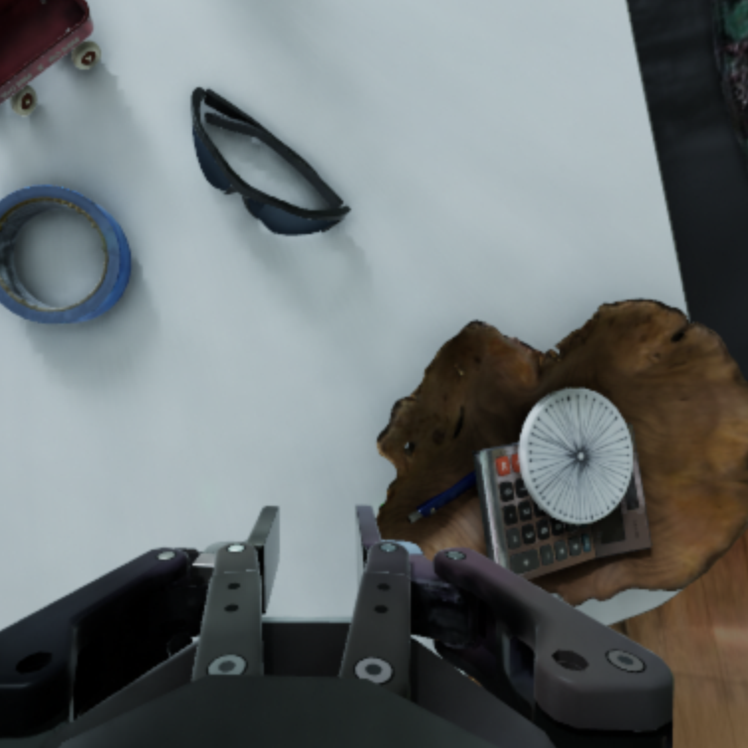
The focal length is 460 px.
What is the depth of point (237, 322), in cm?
36.2
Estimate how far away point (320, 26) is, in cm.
34.7
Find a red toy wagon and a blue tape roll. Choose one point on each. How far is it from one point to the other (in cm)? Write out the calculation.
Red toy wagon: pixel (12, 46), depth ≈ 30.5 cm
Blue tape roll: pixel (14, 296), depth ≈ 32.1 cm
Offset across the image ≈ 16.4 cm
Depth offset = 32.1 − 30.5 = 1.6 cm
Total distance = √(offset across the image² + depth offset²) = √(16.4² + 1.6²) = 16.5 cm
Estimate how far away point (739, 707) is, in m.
1.278
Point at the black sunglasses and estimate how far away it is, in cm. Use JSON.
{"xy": [258, 201], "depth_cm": 31.9}
